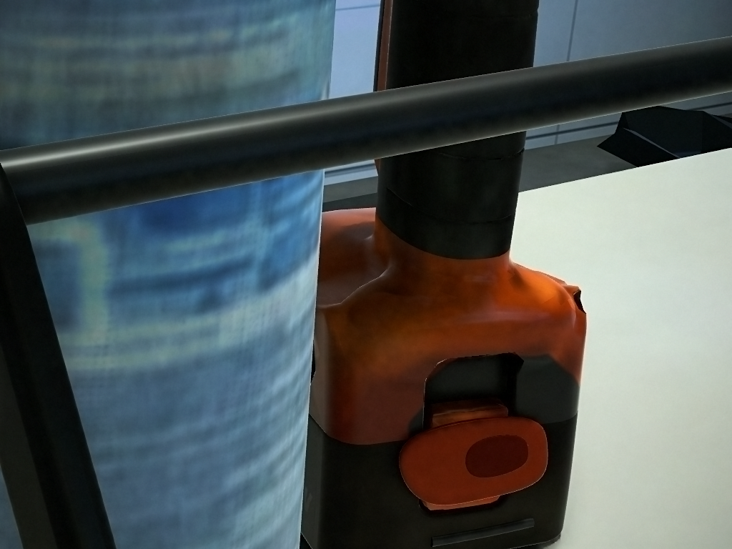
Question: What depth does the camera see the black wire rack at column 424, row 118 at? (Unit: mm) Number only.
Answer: 210

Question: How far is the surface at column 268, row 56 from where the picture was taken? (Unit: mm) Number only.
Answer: 252

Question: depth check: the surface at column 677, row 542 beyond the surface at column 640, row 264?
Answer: No.

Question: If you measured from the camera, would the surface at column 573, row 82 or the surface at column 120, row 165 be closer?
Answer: surface at column 120, row 165

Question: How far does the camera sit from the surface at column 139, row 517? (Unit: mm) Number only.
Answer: 271

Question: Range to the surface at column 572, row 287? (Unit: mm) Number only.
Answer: 395

